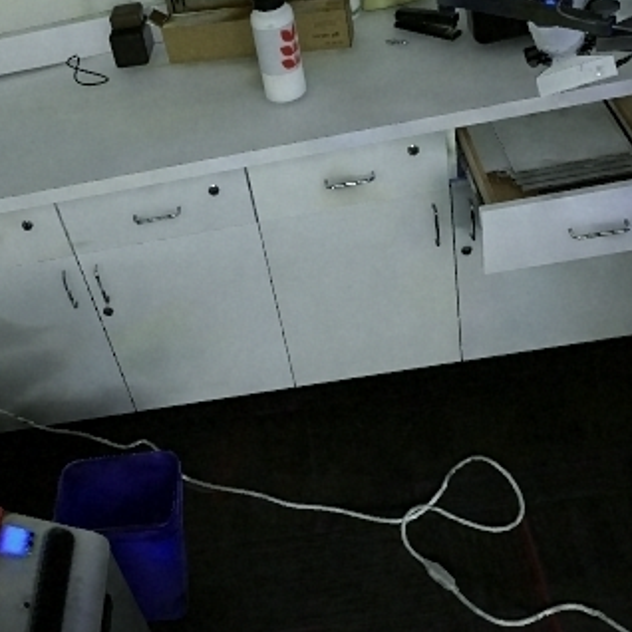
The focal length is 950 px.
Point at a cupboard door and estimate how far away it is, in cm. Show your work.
Pixel: (187, 311)
Endpoints: (107, 335), (276, 304)
Size in the image = sqrt((276 - 107)^2 + (335 - 304)^2) = 172 px
Real size ≈ 42.7 cm
Distance from the camera = focal length * real size / size in the image = 950 * 42.7 / 172 = 235.8 cm
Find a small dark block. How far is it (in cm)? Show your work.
Pixel: (132, 18)
Endpoints: (126, 4), (135, 65)
Size in the image = sqrt((135 - 126)^2 + (65 - 4)^2) = 62 px
Real size ≈ 15.1 cm
Distance from the camera = focal length * real size / size in the image = 950 * 15.1 / 62 = 231.4 cm
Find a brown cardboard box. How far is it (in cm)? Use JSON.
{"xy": [223, 32], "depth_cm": 227.9}
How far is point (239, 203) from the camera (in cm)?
211.3
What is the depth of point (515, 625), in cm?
198.0
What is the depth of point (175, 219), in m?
2.140
